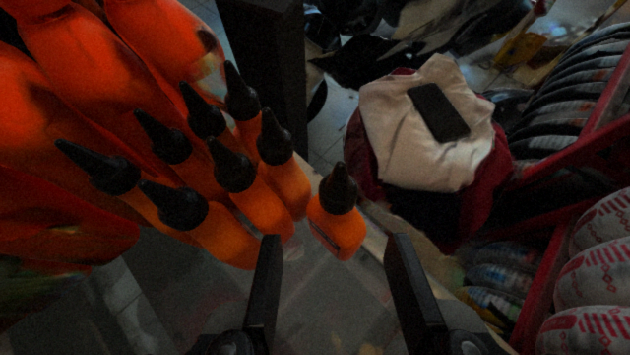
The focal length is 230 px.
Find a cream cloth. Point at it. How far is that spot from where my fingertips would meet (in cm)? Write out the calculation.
Where the fingertips would meet: at (333, 242), depth ≈ 10.4 cm
Cream cloth: at (381, 117), depth ≈ 51.1 cm
Forward = object depth − fingertip depth = 51.1 − 10.4 = 40.7 cm
Right of the fingertips ≈ 13.9 cm
Down from the fingertips ≈ -16.2 cm
Distance = √(forward² + right² + down²) = √(40.7² + 13.9² + (-16.2)²) = 46.0 cm
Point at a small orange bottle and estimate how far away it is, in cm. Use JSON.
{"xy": [190, 219], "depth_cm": 13.8}
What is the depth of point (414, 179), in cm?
44.6
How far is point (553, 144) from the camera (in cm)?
80.1
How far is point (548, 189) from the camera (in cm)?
73.9
